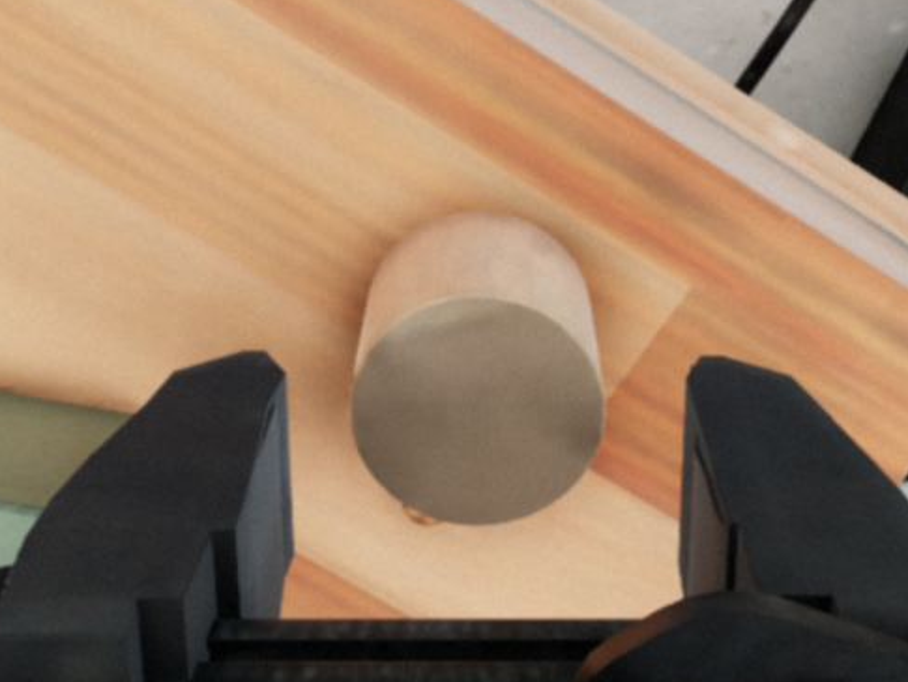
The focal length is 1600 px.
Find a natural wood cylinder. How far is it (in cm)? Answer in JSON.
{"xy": [482, 439], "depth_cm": 18.2}
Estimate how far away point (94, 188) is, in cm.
20.3
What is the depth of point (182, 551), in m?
0.131
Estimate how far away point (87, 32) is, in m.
0.196
